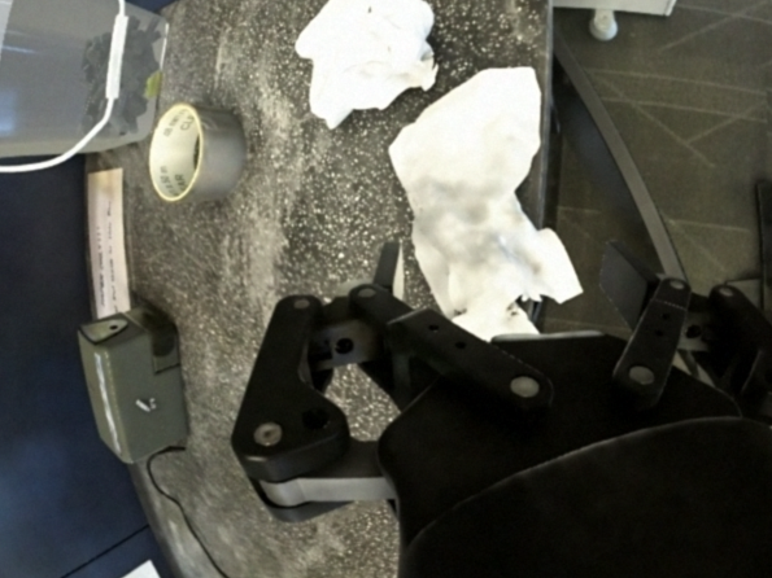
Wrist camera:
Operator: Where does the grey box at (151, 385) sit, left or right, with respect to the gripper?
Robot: Left
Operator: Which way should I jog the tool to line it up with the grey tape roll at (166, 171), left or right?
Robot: Left
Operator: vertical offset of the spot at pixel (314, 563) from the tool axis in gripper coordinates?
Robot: Down 41.4 centimeters
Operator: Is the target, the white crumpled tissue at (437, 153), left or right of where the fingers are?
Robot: Left
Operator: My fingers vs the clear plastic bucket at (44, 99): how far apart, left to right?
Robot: Left 37.2 centimeters
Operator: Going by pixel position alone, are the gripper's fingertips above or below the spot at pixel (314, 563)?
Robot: Above
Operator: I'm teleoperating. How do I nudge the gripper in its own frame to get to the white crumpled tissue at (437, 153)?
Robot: Left 2.6 centimeters, up 2.7 centimeters, forward 7.1 centimeters
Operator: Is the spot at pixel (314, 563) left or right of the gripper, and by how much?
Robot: Left 16.5 centimeters
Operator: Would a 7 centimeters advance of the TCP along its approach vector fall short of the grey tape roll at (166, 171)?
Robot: Yes
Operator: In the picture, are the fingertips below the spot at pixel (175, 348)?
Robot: No
